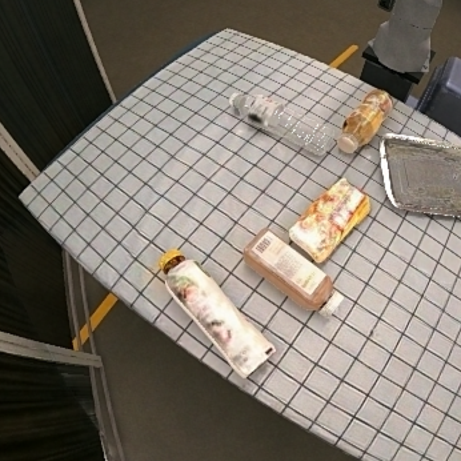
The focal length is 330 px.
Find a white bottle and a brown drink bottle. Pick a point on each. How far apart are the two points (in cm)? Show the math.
White bottle: pixel (233, 343), depth ~ 41.9 cm
Brown drink bottle: pixel (289, 276), depth ~ 46.8 cm
Gap across the image ~ 11.2 cm
Depth gap = 46.8 - 41.9 = 4.9 cm
Straight-line distance = sqrt(gap across the image**2 + depth gap**2) = sqrt(11.2**2 + 4.9**2) = 12.2 cm
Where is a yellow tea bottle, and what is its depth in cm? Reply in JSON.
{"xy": [380, 104], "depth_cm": 61.7}
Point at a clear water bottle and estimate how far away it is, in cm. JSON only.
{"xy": [284, 127], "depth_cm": 59.3}
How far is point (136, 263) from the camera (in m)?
0.518
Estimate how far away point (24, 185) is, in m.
0.865
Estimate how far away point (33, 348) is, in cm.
68.8
